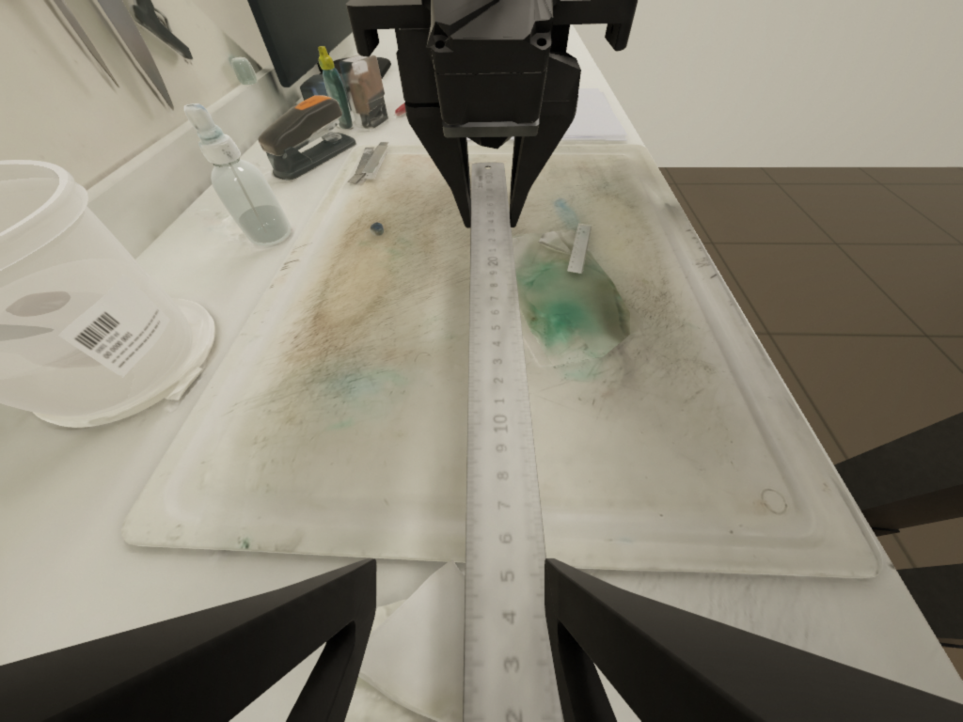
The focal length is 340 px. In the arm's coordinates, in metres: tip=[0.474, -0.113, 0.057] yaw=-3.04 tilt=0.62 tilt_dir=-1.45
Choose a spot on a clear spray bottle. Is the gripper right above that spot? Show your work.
Clear spray bottle: pixel (244, 198)
Spot straight below the gripper: (469, 591)
Gap right in the image ≈ -0.213 m
Gap up in the image ≈ 0.297 m
Image right, in the arm's axes = (cos(yaw), sin(yaw)) = (cos(-3.04), sin(-3.04)) = (-0.995, -0.101)
Image up, in the arm's axes = (-sin(yaw), cos(yaw)) = (0.101, -0.995)
Move = gap right × image right + gap up × image up = -0.213 × (-0.995, -0.101) + 0.297 × (0.101, -0.995) = (0.242, -0.274) m
Goal = tip + move = (0.474, -0.113) + (0.242, -0.274) = (0.716, -0.387) m
Distance to move = √(0.242² + (-0.274)²) = 0.366 m
Lined up (within 0.02 m)? 0.366 ≥ 0.02, so no
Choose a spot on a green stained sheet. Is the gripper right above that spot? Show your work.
Green stained sheet: pixel (562, 308)
Spot straight below the gripper: (469, 591)
Gap right in the image ≈ 0.071 m
Gap up in the image ≈ 0.193 m
Image right, in the arm's axes = (cos(yaw), sin(yaw)) = (cos(-3.04), sin(-3.04)) = (-0.995, -0.101)
Image up, in the arm's axes = (-sin(yaw), cos(yaw)) = (0.101, -0.995)
Move = gap right × image right + gap up × image up = 0.071 × (-0.995, -0.101) + 0.193 × (0.101, -0.995) = (-0.051, -0.199) m
Goal = tip + move = (0.474, -0.113) + (-0.051, -0.199) = (0.423, -0.312) m
Distance to move = √((-0.051)² + (-0.199)²) = 0.205 m
Lined up (within 0.02 m)? 0.205 ≥ 0.02, so no
